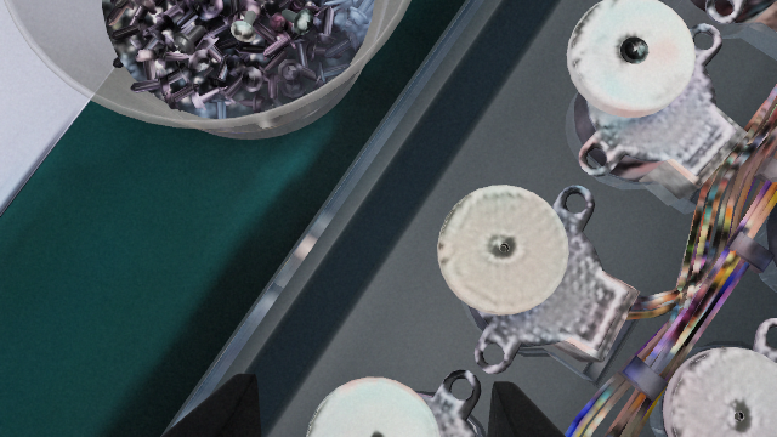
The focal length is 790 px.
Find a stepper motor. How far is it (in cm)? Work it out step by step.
Pixel: (645, 132)
Opposite edges: (574, 107), (715, 91)
Size in the image = √((715 - 574)² + (107 - 91)²) = 142 px
Actual size ≈ 2.5 cm
Depth = focal length × actual size / size in the image = 790 × 2.5 / 142 = 13.9 cm
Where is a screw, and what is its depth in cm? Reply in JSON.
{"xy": [181, 39], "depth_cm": 14.8}
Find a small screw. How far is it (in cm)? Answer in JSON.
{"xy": [306, 21], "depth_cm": 15.0}
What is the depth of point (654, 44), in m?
0.138
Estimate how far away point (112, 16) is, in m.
0.152
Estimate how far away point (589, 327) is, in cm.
13.9
